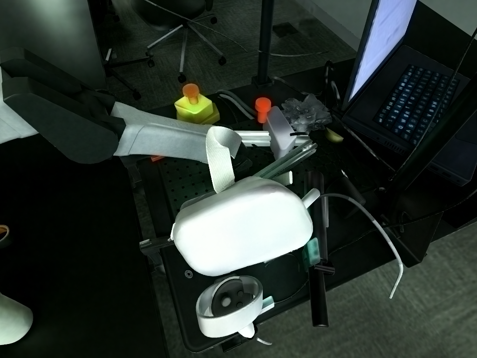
The white vr controller at (235, 308) is approximately 8 centimeters in width.
In this photo, of the white vr controller at (235, 308) and the white vr headset, the more distant one is the white vr controller.
